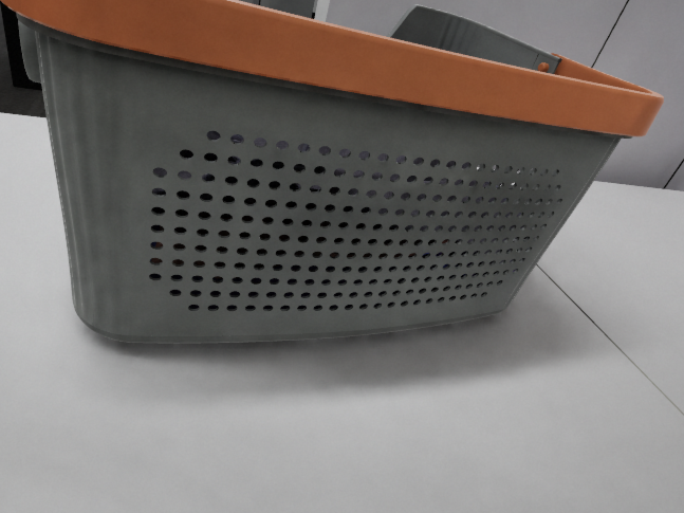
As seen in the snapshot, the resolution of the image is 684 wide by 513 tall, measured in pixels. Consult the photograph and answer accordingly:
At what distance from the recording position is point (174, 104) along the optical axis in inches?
7.11

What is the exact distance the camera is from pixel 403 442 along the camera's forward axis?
26.2cm

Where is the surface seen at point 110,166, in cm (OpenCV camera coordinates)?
(-10.1, -3.9, 19.3)

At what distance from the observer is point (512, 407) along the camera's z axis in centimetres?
30.5

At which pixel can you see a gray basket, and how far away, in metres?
(251, 75), 0.176 metres

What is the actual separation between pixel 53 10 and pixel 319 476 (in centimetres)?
23.1

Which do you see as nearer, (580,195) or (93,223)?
(93,223)

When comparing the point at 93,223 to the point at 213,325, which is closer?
the point at 93,223

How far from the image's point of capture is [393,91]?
189mm

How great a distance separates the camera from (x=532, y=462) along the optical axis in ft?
0.90

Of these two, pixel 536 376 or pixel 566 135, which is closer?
pixel 566 135

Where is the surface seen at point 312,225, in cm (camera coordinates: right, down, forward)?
(-1.6, -1.6, 23.5)

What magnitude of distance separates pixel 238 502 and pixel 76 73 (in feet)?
0.65

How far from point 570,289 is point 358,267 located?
29.4 cm

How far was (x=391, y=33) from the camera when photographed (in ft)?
1.45

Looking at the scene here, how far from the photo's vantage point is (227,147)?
0.20m

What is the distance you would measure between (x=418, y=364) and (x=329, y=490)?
0.11m

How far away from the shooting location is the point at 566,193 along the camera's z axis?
295mm
